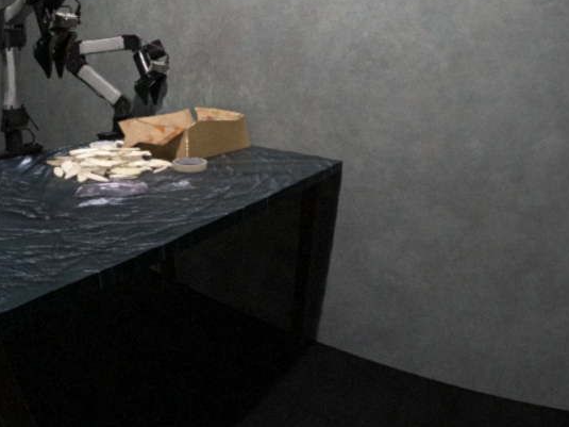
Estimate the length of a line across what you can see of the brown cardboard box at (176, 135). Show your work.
Real span ≈ 41.8 cm
Edge pixels: (123, 142), (246, 126)
Span in the image = √((246 - 123)² + (142 - 126)²) = 124 px
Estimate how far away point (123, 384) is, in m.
1.085
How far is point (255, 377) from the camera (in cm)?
117.1
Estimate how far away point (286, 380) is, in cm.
115.7
